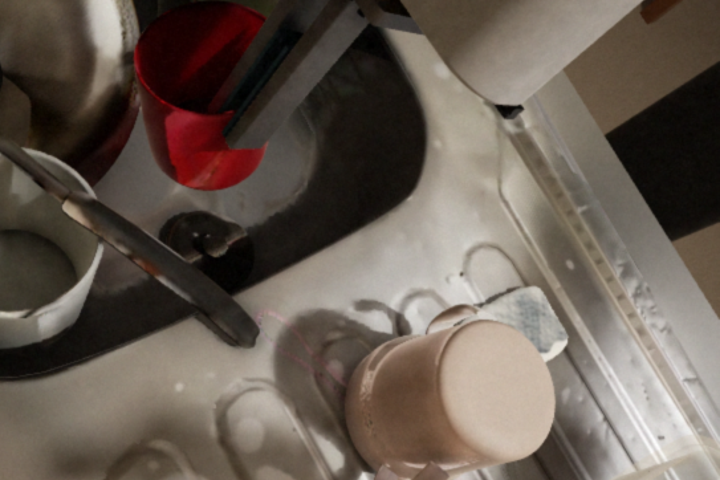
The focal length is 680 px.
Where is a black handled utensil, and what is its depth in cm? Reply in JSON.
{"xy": [158, 255], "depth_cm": 35.8}
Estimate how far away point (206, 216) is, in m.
0.489
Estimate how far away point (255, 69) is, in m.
0.284
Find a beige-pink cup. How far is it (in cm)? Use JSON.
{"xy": [480, 409], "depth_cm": 30.8}
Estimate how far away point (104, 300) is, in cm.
45.7
